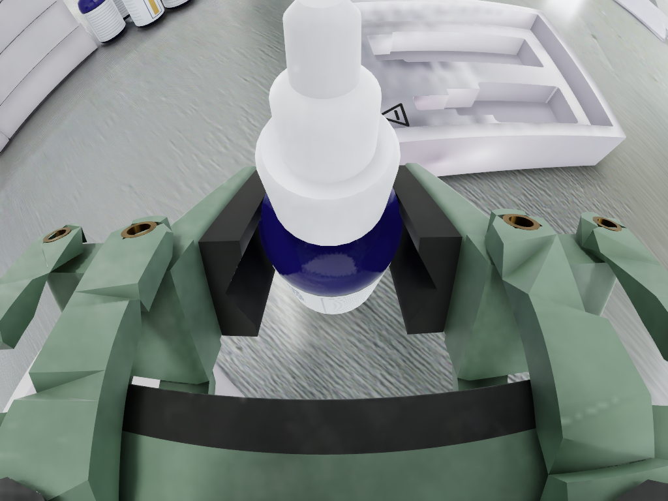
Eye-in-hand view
Between the point at (417, 295) and the dropper bottle near (106, 10), the one that lies farther from the camera is the dropper bottle near (106, 10).
Going straight from the dropper bottle near (106, 10) to the point at (417, 295) covers 364 millimeters.
The range from the camera to the point at (399, 182) is 80 millimeters.
The z-distance from the camera to the point at (483, 382) is 53 millimeters.
The distance from the camera to the point at (464, 32) exceeds that to the point at (416, 181) by 111 millimeters.
The camera sees the point at (406, 17) at a depth of 192 millimeters.
The point at (410, 65) lies at roughly 180 millimeters from the camera.
